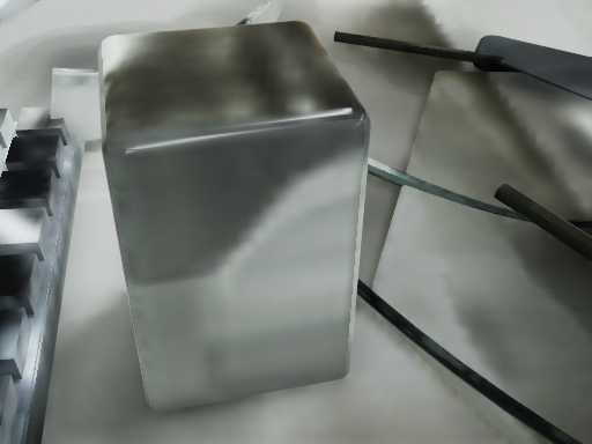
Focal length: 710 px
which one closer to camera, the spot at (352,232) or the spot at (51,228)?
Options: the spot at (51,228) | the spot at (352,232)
the spot at (352,232)
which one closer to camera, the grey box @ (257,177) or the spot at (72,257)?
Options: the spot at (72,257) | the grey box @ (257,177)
the grey box @ (257,177)
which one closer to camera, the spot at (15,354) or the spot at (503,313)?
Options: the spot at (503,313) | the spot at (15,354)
the spot at (15,354)
